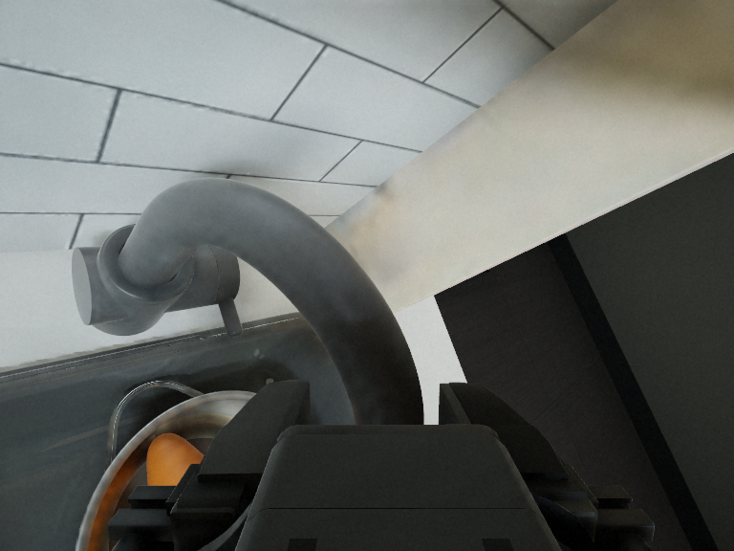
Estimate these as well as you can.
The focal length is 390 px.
Quick check: fingertips to the gray cylinder, along the approach axis, how far?
3.1 inches.
Where is the gray cylinder left-right relative to the gripper fingers, and how far?
2.8 inches left.
Sideways move to line up with point <305, 97>, please.
1.0 inches left.
Is point <454, 237> positioned less than 3 inches from the arm's fingertips?
No.
How far does the hand need to go straight ahead to be even with point <4, 140>?
0.6 inches.
Point <4, 140>: lateral and vertical shift needed to align the TCP?
4.3 inches left, then 3.1 inches up.
At what distance from the camera does point <305, 97> appear?
5.5 inches.
Homework: in the wrist camera image, how far above or below the gripper axis is the gray cylinder?
1.3 inches up.
